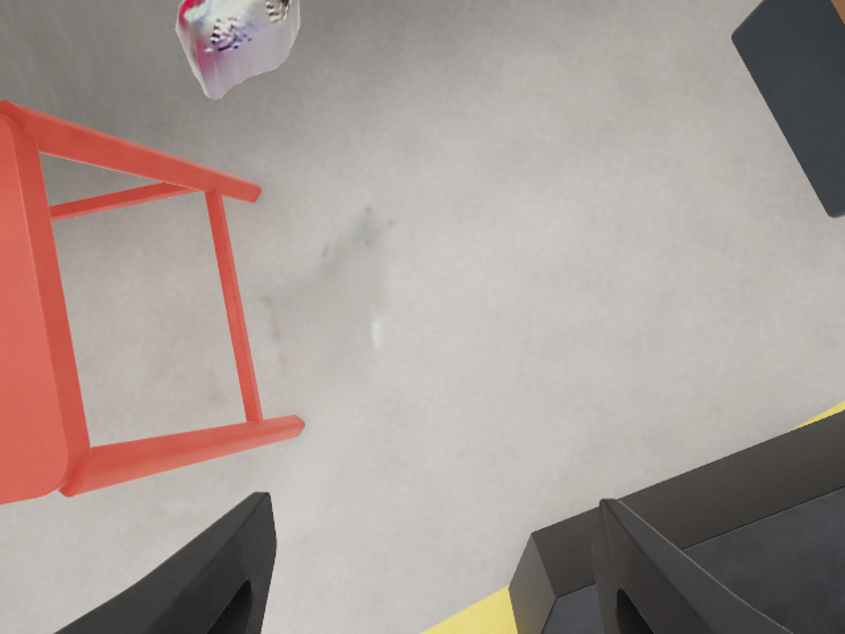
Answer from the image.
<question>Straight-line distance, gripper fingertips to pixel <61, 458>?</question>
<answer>436mm.</answer>
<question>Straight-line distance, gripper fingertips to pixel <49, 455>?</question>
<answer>442mm.</answer>
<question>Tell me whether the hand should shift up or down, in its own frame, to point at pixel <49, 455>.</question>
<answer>Down.</answer>
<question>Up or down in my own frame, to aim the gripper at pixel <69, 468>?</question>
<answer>Down.</answer>
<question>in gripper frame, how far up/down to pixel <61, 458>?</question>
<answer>Down by 206mm.</answer>
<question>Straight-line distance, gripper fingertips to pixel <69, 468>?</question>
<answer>437mm.</answer>
